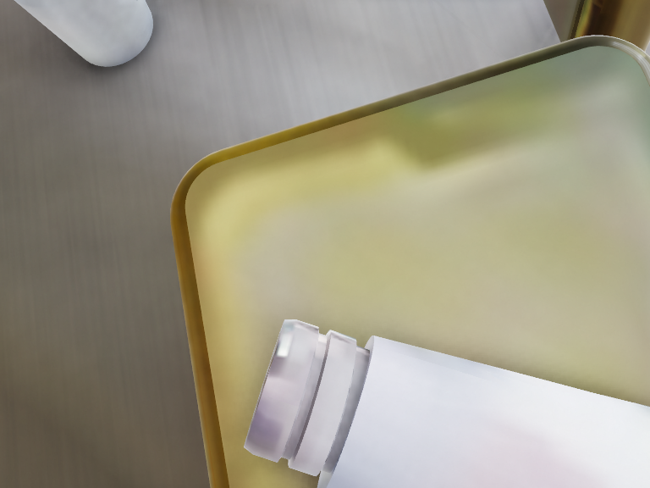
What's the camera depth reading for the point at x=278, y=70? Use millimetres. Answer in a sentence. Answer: From where the picture was taken, the point at x=278, y=70 is about 399 mm away.
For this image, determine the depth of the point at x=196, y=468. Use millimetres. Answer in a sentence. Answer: From the lens, the point at x=196, y=468 is about 336 mm away.
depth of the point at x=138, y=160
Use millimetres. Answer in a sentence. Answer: Relative to the camera, the point at x=138, y=160 sits at a depth of 396 mm.
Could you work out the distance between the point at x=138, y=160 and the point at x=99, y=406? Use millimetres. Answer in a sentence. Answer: The direct distance between the point at x=138, y=160 and the point at x=99, y=406 works out to 137 mm.
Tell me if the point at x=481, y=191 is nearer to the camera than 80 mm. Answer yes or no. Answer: no
